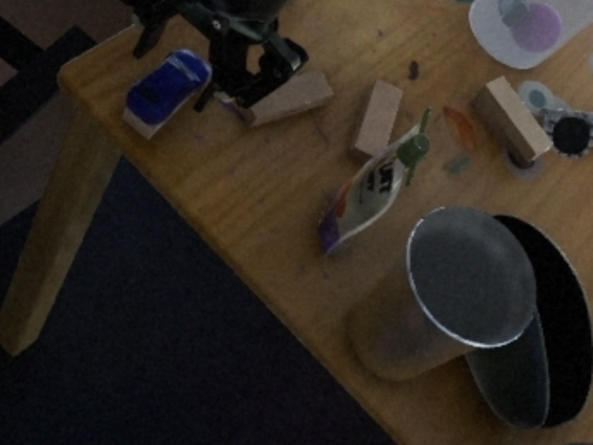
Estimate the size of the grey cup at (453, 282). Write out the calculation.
Physical span ≈ 13.3 cm
Edges: (351, 319), (527, 256)
Span in the image = √((527 - 351)² + (319 - 256)²) = 187 px
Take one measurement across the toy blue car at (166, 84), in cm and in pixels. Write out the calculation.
Physical span ≈ 3.0 cm
Edges: (154, 70), (182, 103)
Span in the image = √((182 - 154)² + (103 - 70)²) = 43 px
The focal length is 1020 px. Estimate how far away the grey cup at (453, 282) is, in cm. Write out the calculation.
Depth = focal length · physical span / span in the image = 1020 · 13.3 / 187 = 72.5 cm
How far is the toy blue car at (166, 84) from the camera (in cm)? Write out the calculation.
Depth = focal length · physical span / span in the image = 1020 · 3.0 / 43 = 71.2 cm
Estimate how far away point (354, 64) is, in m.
0.86
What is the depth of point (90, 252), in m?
1.23
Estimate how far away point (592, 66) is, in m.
1.00
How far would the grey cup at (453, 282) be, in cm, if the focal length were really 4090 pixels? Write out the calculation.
Depth = focal length · physical span / span in the image = 4090 · 13.3 / 187 = 290.9 cm
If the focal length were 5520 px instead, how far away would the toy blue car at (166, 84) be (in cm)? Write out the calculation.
Depth = focal length · physical span / span in the image = 5520 · 3.0 / 43 = 385.1 cm
